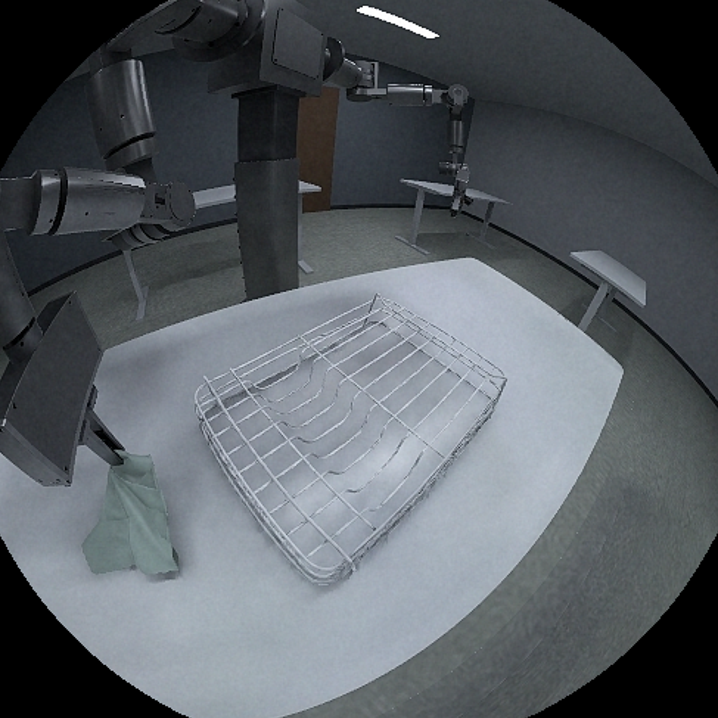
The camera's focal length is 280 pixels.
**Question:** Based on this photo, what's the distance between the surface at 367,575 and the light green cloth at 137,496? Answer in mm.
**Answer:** roughly 287 mm

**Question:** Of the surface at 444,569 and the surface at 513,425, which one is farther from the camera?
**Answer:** the surface at 513,425

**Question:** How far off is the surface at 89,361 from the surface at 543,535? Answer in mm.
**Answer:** roughly 1532 mm

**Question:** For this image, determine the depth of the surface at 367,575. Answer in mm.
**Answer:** roughly 245 mm

